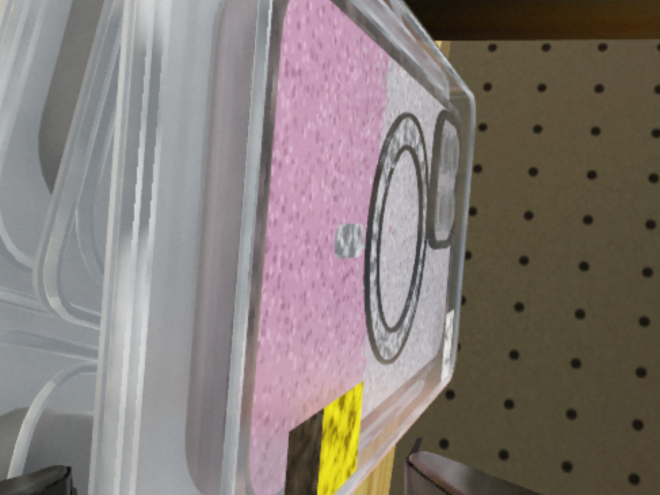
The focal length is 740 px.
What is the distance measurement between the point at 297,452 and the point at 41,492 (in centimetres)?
3.5

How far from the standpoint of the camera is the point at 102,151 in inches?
3.70

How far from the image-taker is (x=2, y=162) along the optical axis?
0.10 meters

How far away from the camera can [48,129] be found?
0.337ft

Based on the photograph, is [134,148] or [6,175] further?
[6,175]

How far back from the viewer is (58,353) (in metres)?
0.11

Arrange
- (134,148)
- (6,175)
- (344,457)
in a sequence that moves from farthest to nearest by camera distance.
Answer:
(344,457) → (6,175) → (134,148)

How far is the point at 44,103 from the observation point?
10.6 centimetres

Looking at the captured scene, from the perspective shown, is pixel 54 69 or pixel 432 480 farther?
pixel 54 69

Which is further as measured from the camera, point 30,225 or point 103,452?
point 30,225

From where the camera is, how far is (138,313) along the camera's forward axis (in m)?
0.08

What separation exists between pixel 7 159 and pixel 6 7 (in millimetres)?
20

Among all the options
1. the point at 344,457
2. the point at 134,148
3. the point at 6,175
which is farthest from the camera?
the point at 344,457

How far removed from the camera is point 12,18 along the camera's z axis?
0.317 feet

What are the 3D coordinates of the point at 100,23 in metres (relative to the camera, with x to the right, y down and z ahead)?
(-0.030, -0.029, 0.095)

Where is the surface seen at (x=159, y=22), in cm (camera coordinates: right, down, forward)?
(-1.9, -2.5, 8.0)

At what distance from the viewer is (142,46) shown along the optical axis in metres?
0.08

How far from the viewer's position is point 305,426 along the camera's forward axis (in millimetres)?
105

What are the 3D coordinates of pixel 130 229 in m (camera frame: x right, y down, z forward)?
(-0.021, -0.002, 0.079)

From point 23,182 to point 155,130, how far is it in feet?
0.11

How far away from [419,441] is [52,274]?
5.3 cm

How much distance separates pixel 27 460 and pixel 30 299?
2.3cm

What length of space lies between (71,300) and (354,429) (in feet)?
0.19
